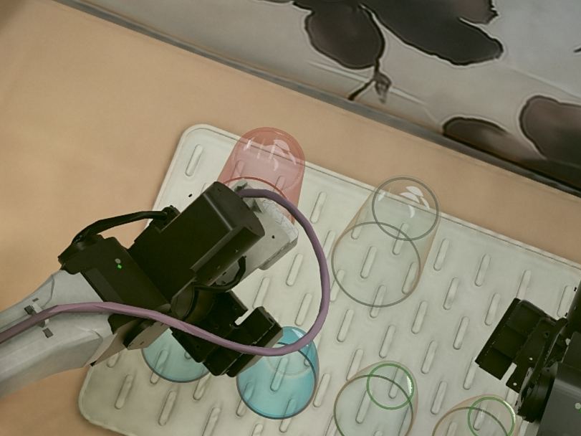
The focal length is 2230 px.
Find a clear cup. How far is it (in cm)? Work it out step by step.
Location: (375, 237)
Edge pixels: (354, 216), (423, 266)
Size in the image = √((423 - 354)² + (266 - 216)²) = 85 px
Physical size ≈ 7.9 cm
Distance = focal length × physical size / size in the image = 2230 × 7.9 / 85 = 207.3 cm
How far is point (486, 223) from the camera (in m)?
2.111
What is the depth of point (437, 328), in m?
2.061
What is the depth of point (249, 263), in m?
1.789
